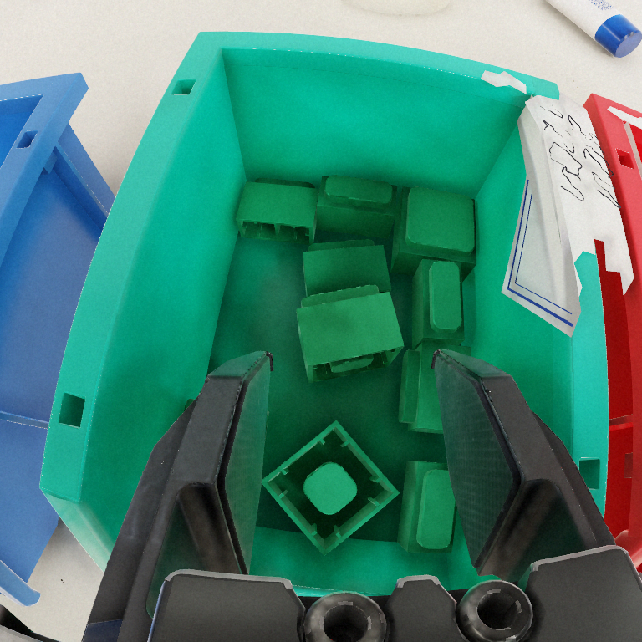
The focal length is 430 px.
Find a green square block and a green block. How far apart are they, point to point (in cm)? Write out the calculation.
Green square block: at (344, 328), depth: about 13.4 cm
Green block: at (277, 221), depth: about 16.2 cm
Gap across the image: about 4.8 cm
Depth gap = 16.2 - 13.4 = 2.8 cm
Total distance = sqrt(gap across the image^2 + depth gap^2) = sqrt(4.8^2 + 2.8^2) = 5.6 cm
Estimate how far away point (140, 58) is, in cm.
21.8
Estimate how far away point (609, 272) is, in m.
0.12
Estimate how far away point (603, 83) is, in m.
0.24
